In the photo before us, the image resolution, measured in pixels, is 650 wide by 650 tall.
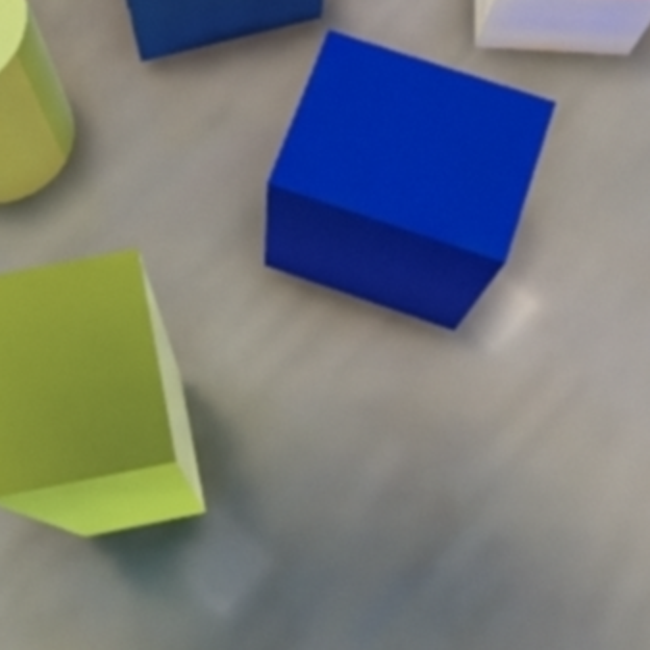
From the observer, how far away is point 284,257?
0.141m

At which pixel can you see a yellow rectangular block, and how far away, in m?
(82, 353), 0.086 m

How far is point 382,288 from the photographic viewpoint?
14.0cm

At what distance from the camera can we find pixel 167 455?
0.272 feet

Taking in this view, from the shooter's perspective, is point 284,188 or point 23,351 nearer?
point 23,351

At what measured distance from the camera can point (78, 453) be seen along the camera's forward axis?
82 mm

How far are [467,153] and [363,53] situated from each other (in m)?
0.022

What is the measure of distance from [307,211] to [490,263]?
0.027 meters

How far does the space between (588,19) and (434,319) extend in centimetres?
6.3

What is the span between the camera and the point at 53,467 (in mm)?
81

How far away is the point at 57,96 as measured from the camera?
14.0 centimetres

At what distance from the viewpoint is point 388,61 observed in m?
0.127

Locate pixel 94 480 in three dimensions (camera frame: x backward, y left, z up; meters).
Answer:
(-0.083, 0.024, -0.016)

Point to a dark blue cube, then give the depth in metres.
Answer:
(448, 169), 0.122 metres

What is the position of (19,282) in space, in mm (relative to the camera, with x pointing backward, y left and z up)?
(-87, 33, 5)

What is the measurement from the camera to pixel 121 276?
0.291ft

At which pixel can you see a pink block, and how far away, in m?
[603, 21], 0.159 m

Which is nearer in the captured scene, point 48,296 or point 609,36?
point 48,296
